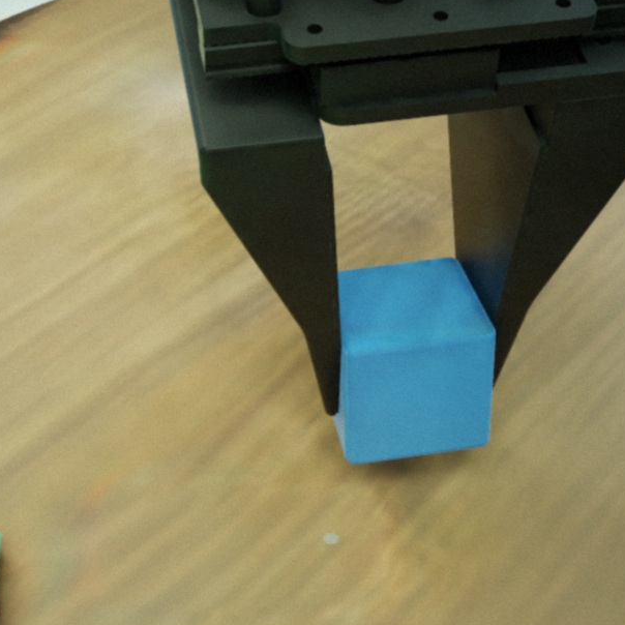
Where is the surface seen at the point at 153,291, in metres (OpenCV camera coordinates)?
(-0.042, -0.006, 0.343)

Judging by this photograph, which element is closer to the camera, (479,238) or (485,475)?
(479,238)

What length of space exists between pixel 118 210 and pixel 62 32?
12.1 cm

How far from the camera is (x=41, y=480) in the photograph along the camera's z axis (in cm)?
28.8

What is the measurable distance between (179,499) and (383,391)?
55 millimetres

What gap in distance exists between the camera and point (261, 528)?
276mm

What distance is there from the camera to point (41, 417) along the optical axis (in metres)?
0.305

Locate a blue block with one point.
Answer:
(400, 400)

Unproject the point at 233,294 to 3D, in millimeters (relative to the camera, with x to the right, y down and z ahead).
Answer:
(-21, -5, 342)

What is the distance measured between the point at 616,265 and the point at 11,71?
21.7 centimetres

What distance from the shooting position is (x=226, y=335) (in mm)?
328

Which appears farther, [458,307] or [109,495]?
[109,495]

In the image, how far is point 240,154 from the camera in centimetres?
21.2

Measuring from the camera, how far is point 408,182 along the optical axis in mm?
384

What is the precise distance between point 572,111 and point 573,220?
0.089ft

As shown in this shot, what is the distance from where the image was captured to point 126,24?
472 mm

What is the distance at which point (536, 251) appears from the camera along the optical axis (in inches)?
9.61
